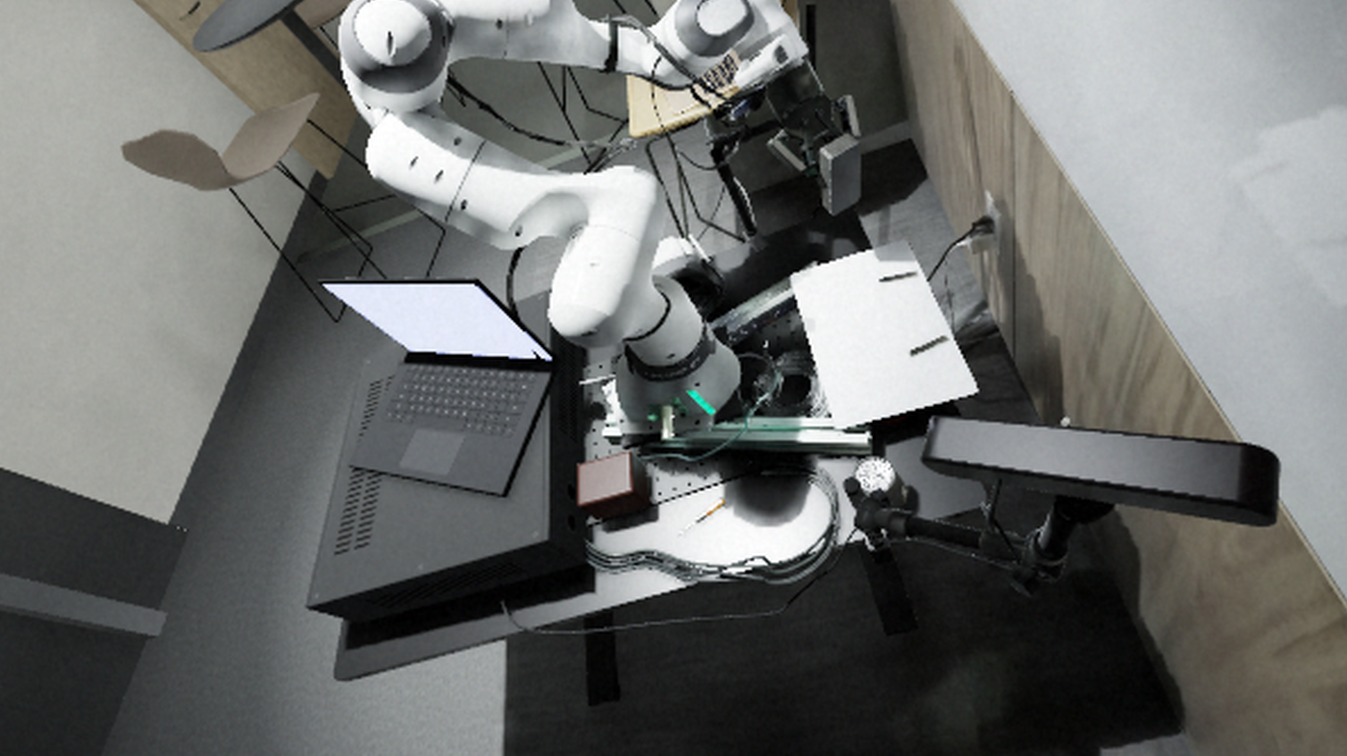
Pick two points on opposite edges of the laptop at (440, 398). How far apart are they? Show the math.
True size ≈ 33.7 cm
Endpoints: (438, 277), (442, 485)
Size in pixels = √((442 - 438)² + (485 - 277)²) = 208 px
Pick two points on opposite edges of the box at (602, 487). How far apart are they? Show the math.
True size ≈ 11.1 cm
Endpoints: (577, 494), (646, 476)
Size in pixels = √((646 - 577)² + (494 - 476)²) = 71 px
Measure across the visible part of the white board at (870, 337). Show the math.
True size ≈ 20.1 cm
Endpoints: (813, 355), (942, 315)
Size in pixels = √((942 - 813)² + (355 - 315)²) = 135 px
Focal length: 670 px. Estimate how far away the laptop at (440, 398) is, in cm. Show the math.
Distance from the camera = focal length × true size / size in pixels = 670 × 33.7 / 208 = 108.6 cm
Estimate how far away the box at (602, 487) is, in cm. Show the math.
Distance from the camera = focal length × true size / size in pixels = 670 × 11.1 / 71 = 104.7 cm
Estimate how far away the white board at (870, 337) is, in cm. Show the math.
Distance from the camera = focal length × true size / size in pixels = 670 × 20.1 / 135 = 99.8 cm
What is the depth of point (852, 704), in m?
1.450
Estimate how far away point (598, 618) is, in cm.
167.9
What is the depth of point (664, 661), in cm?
165.0
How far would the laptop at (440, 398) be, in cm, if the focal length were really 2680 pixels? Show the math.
Distance from the camera = focal length × true size / size in pixels = 2680 × 33.7 / 208 = 434.2 cm
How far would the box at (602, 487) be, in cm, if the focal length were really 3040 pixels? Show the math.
Distance from the camera = focal length × true size / size in pixels = 3040 × 11.1 / 71 = 475.3 cm
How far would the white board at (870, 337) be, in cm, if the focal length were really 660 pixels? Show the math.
Distance from the camera = focal length × true size / size in pixels = 660 × 20.1 / 135 = 98.3 cm
